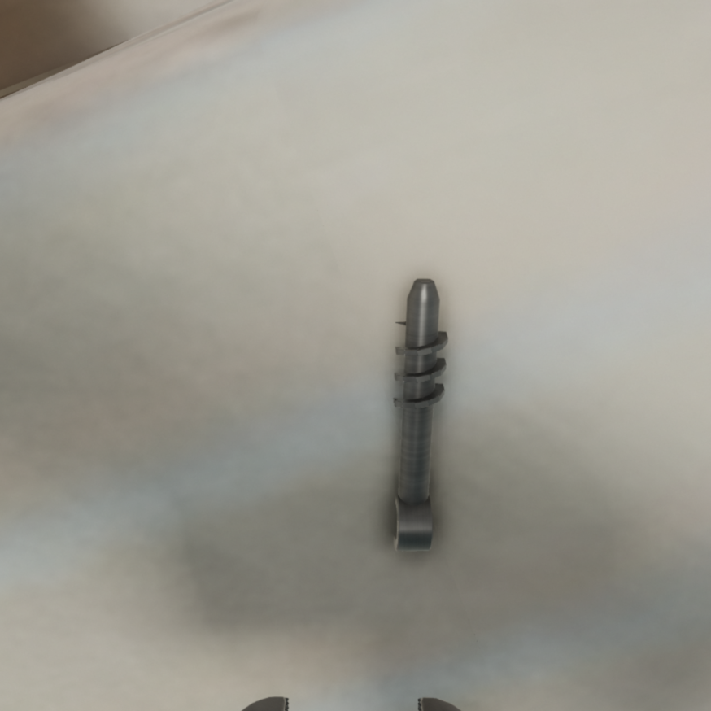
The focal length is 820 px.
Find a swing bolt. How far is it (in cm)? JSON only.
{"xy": [420, 401], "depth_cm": 17.7}
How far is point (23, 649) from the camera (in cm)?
20.6
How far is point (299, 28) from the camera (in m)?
0.17
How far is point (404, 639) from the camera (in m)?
0.21
